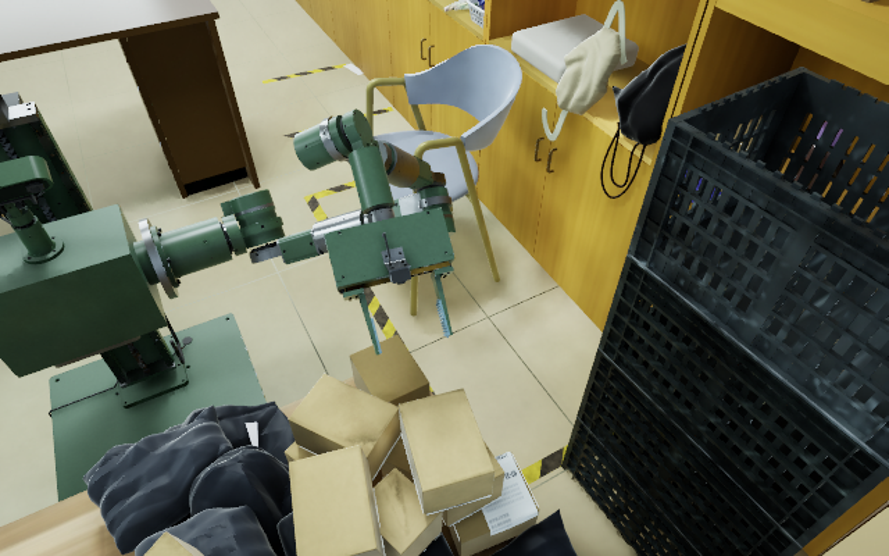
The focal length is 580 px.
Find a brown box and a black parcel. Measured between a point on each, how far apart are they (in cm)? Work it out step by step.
Brown box: pixel (438, 441), depth ≈ 73.5 cm
Black parcel: pixel (163, 480), depth ≈ 79.8 cm
Offset in the image plane ≈ 38.3 cm
Depth offset = 79.8 - 73.5 = 6.3 cm
Total distance = √(offset in the image plane² + depth offset²) = √(38.3² + 6.3²) = 38.8 cm
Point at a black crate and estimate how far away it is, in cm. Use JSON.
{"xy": [664, 466], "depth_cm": 125.8}
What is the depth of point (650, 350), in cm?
128.3
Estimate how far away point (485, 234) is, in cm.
197.7
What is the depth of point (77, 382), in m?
1.611
